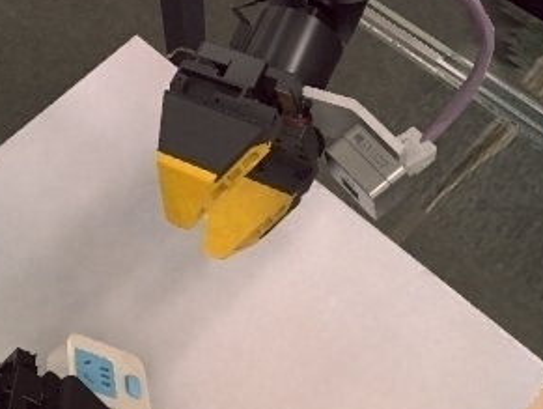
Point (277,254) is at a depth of 58 cm.
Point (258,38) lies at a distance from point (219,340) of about 27 cm.
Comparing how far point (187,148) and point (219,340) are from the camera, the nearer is point (187,148).
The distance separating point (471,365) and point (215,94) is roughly 35 cm.
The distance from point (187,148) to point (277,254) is 26 cm.
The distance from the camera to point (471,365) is 55 cm.
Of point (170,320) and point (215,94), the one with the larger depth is point (170,320).
